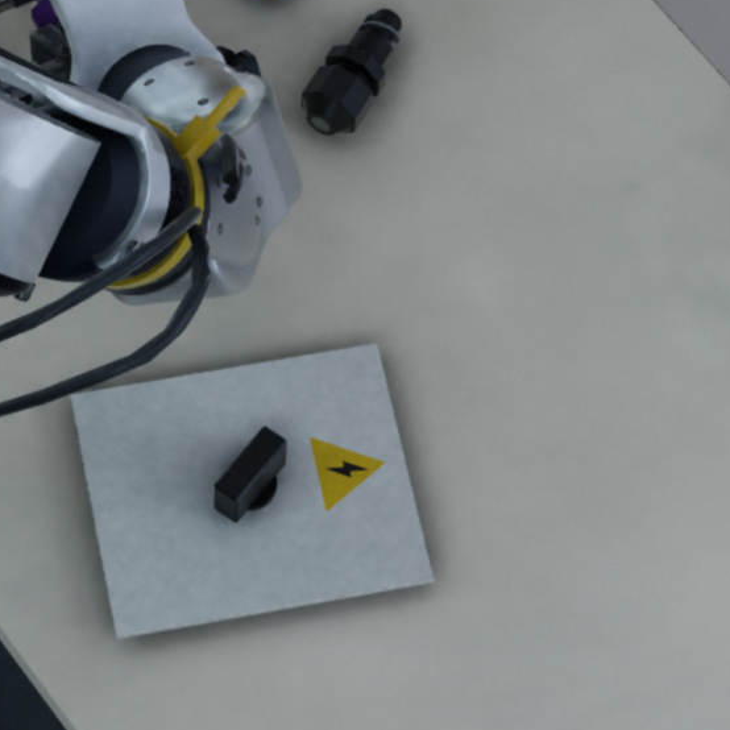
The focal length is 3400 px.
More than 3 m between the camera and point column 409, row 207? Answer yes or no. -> no
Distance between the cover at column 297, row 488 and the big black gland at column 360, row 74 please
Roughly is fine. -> 0.2 m
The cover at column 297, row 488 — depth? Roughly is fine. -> 1.4 m
